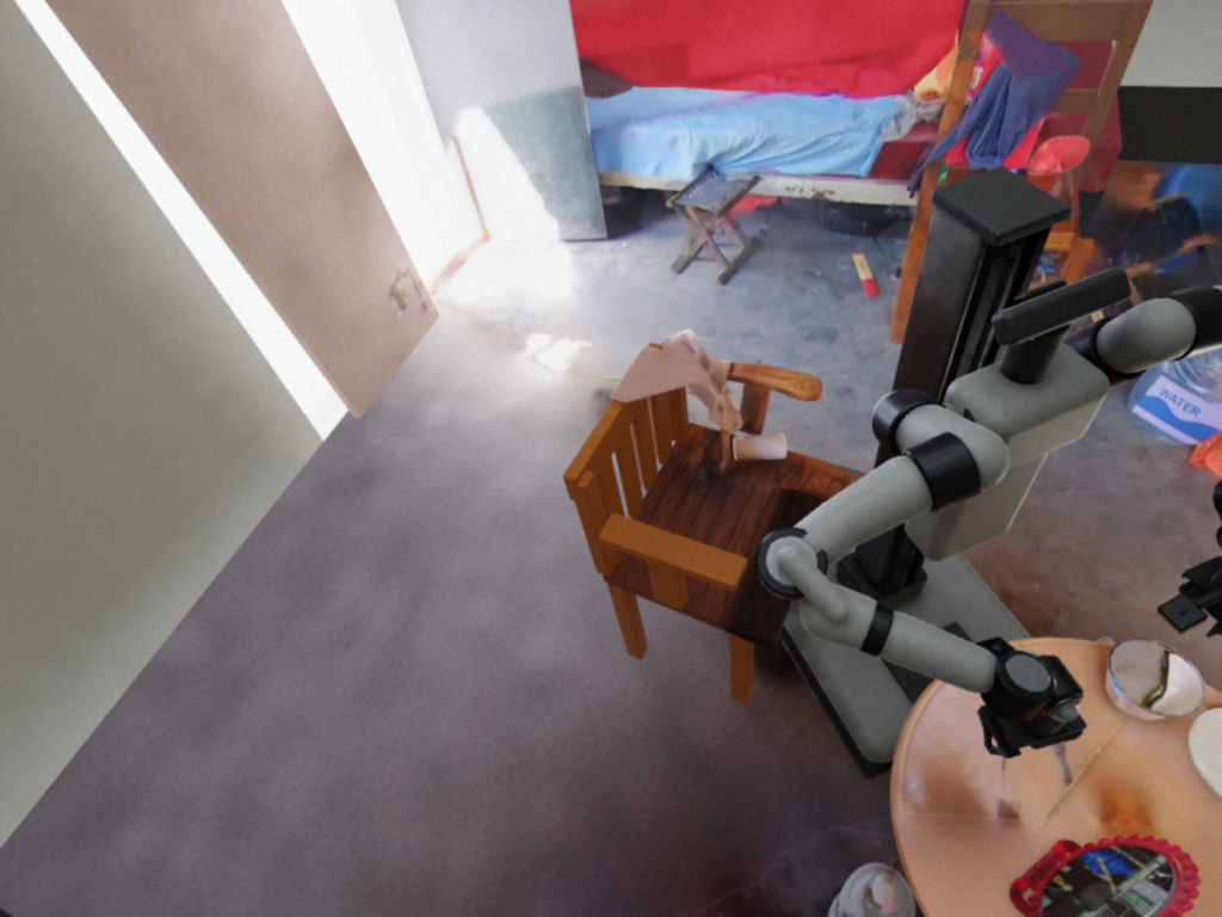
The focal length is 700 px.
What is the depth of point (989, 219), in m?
0.871
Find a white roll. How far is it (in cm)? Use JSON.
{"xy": [746, 447], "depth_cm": 166.7}
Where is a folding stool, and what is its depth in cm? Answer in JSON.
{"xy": [721, 211], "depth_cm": 260.6}
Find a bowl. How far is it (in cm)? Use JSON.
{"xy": [1133, 678], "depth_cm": 118.8}
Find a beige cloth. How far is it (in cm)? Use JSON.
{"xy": [722, 368], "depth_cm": 157.5}
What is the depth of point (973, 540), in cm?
122.4
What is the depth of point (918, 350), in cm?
109.7
